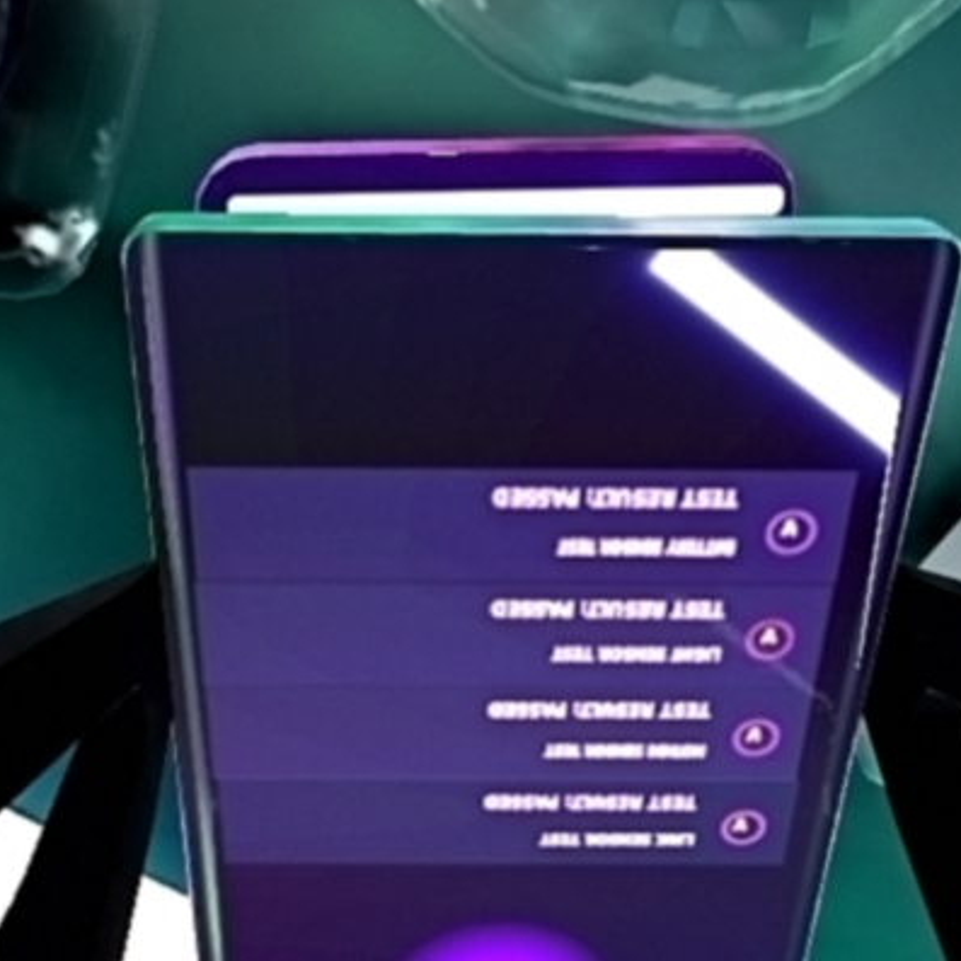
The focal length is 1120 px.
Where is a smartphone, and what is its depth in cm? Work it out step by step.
Location: (381, 473)
Opposite edges: (160, 603), (885, 603)
Size in the image = 885 - 160 = 725 px
Actual size ≈ 7.2 cm
Depth = focal length · actual size / size in the image = 1120 · 7.2 / 725 = 11.1 cm
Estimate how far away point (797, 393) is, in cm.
10.1
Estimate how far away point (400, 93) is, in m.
0.159
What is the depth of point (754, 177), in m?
0.136
